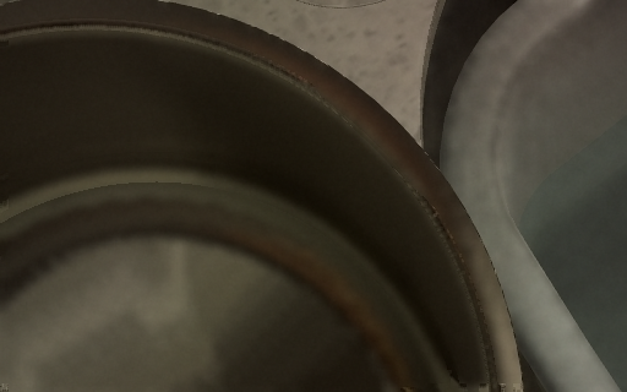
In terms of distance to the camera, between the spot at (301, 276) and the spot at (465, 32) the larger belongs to the spot at (465, 32).
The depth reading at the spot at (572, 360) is 50.9 cm.
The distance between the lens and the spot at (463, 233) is 37.0 cm.
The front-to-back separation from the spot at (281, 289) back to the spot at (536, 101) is 8.3 cm.
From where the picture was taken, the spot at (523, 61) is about 53.2 cm away.
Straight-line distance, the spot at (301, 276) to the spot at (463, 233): 11.4 cm.
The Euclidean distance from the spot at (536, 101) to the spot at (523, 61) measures 3.2 cm.
